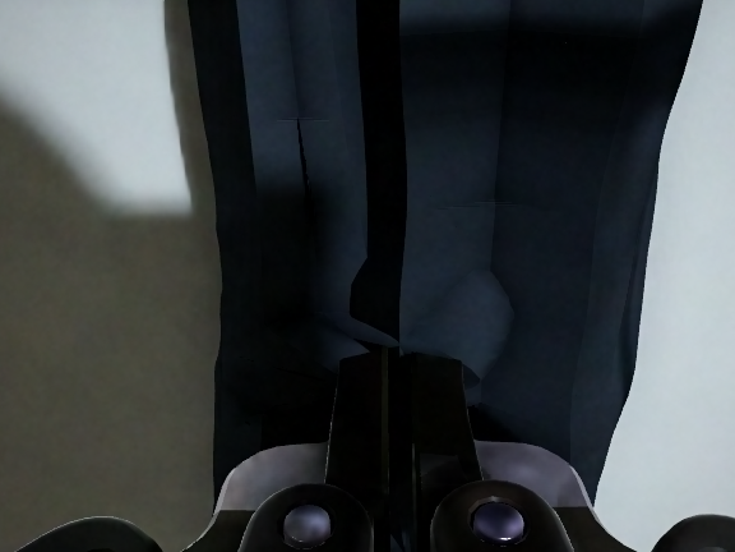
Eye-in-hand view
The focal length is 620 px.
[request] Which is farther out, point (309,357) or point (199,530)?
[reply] Point (199,530)
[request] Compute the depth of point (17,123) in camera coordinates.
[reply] 12.4 cm
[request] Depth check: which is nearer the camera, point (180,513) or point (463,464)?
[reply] Point (463,464)
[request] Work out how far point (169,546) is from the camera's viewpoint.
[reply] 17.9 cm
